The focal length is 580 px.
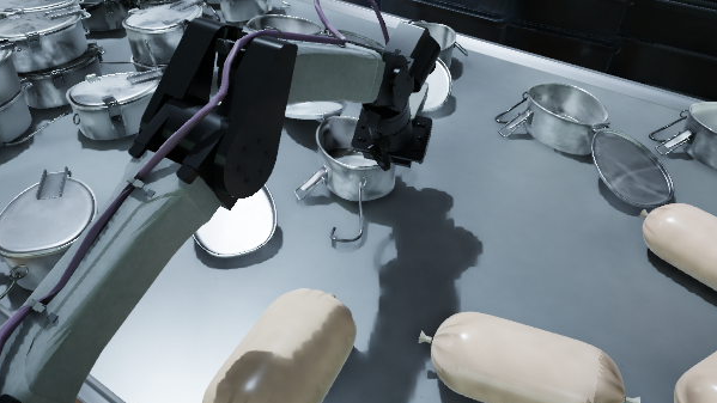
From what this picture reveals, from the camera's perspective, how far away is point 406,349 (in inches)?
25.52

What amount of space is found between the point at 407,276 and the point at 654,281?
0.32 m

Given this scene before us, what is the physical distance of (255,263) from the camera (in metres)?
0.75

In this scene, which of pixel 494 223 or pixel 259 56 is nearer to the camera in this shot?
pixel 259 56

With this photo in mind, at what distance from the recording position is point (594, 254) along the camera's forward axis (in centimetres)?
79.1

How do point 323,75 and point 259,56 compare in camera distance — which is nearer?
point 259,56

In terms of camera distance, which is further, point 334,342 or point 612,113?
point 612,113

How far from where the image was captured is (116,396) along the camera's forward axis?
591 millimetres

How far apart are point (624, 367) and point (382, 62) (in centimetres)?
42.7

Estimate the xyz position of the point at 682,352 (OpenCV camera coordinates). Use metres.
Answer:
(0.372, 0.173, 0.660)

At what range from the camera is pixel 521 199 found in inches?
34.90

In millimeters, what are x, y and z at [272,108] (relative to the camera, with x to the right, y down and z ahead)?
(-66, -72, 447)

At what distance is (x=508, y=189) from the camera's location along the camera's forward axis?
0.91 meters

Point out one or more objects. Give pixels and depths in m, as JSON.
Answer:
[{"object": "sausage", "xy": [670, 226], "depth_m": 0.744}]

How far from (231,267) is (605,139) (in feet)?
2.04

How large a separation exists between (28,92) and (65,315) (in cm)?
83.0

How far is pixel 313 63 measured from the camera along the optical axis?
507 mm

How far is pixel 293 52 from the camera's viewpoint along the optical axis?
445 millimetres
